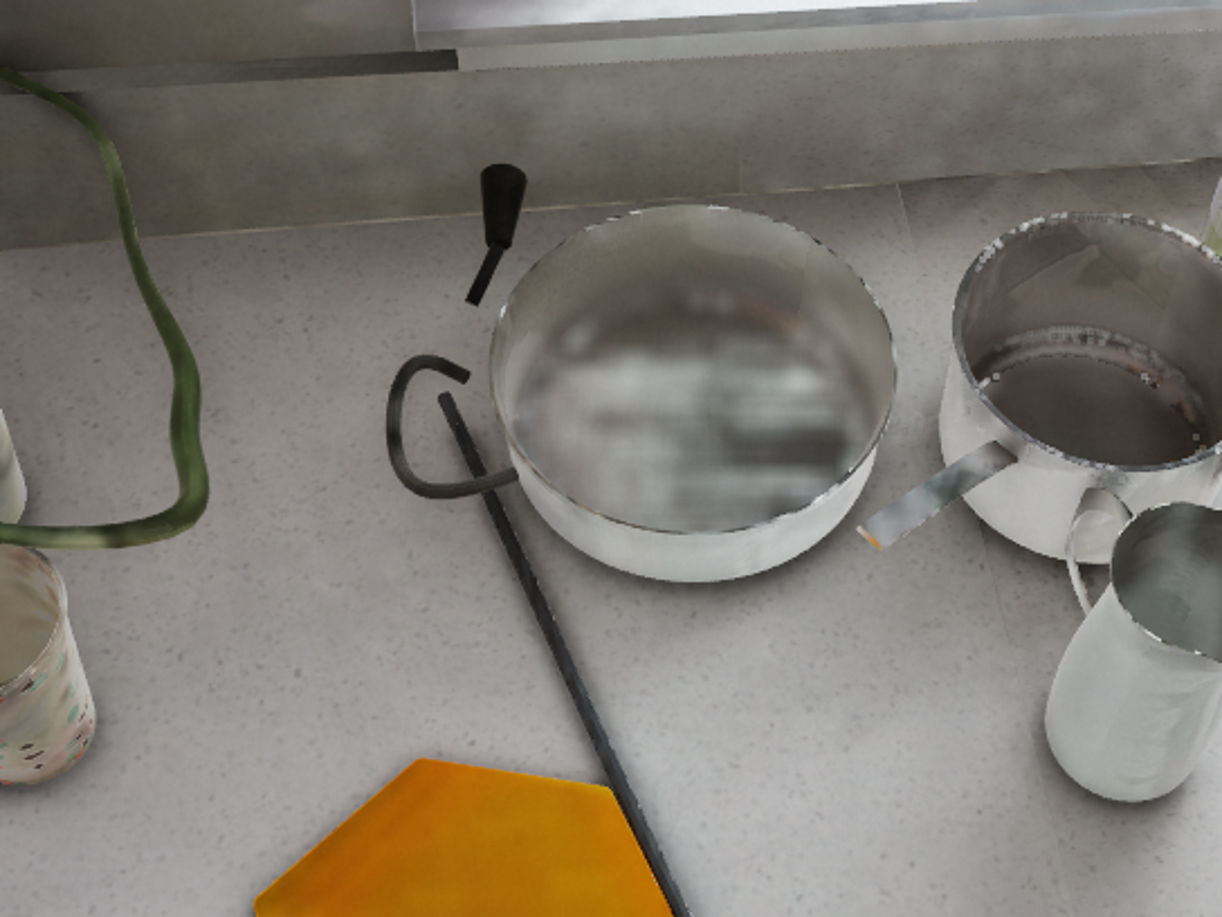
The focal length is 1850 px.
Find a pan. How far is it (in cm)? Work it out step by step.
Location: (625, 394)
Endpoints: (496, 320), (873, 459)
Size in pixels = √((873 − 496)² + (459 − 320)²) = 402 px
Real size ≈ 21.9 cm
Distance from the camera = focal length × real size / size in pixels = 1850 × 21.9 / 402 = 100.8 cm
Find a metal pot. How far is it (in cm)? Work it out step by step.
Location: (1054, 351)
Endpoints: (1026, 547), (1163, 223)
Size in pixels = √((1163 − 1026)² + (547 − 223)²) = 352 px
Real size ≈ 19.3 cm
Distance from the camera = focal length × real size / size in pixels = 1850 × 19.3 / 352 = 101.4 cm
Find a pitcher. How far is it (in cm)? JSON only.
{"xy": [1137, 693], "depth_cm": 85.3}
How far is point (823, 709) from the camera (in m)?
0.954
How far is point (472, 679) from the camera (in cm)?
94.7
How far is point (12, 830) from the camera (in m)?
0.883
